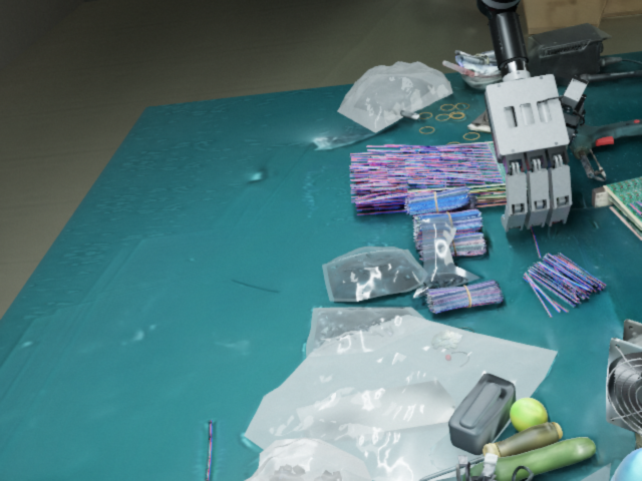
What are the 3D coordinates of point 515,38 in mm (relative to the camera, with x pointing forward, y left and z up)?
(1100, -292, 304)

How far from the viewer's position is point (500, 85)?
109.0 cm

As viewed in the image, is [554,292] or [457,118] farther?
[457,118]

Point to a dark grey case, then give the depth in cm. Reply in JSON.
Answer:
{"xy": [483, 423], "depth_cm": 83.1}

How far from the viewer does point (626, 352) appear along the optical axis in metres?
0.741

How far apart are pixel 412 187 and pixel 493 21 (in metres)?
0.298

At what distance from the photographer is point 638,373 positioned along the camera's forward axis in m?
0.742

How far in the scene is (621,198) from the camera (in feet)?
3.860

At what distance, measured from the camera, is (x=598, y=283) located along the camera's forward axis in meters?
1.035

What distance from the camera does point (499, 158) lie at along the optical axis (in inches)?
42.72

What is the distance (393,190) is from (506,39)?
1.017 ft

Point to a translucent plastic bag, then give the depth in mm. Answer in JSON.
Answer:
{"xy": [390, 93], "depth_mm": 1640}

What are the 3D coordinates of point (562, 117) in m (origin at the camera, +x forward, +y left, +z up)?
(1.067, -0.352, 0.180)

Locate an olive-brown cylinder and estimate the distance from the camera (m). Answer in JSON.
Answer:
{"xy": [516, 445], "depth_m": 0.805}

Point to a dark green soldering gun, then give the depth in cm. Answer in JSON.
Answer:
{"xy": [583, 142], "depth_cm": 135.2}

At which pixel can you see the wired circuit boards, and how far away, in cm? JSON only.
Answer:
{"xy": [471, 171], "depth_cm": 127.5}

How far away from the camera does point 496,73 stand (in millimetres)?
1635

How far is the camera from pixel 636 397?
757mm

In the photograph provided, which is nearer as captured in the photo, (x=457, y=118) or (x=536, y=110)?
(x=536, y=110)

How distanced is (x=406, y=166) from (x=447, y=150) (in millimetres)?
100

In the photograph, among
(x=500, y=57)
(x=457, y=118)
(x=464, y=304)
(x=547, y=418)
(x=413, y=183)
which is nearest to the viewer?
(x=547, y=418)

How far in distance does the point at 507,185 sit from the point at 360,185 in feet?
0.910
